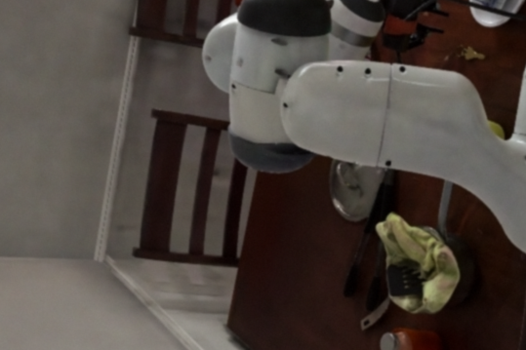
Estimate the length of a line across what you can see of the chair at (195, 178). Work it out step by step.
Physical size ≈ 40.4 cm
Edge pixels: (184, 263), (204, 117)
Size in pixels = sqrt((204 - 184)^2 + (263 - 117)^2) = 147 px
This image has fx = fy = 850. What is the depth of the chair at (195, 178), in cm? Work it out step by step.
Depth = focal length * physical size / size in pixels = 850 * 40.4 / 147 = 233.6 cm
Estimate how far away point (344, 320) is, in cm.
185.0
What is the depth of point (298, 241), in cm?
201.8
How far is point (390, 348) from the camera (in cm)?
154.9
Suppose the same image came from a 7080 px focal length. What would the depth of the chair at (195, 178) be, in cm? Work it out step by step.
Depth = focal length * physical size / size in pixels = 7080 * 40.4 / 147 = 1945.8 cm
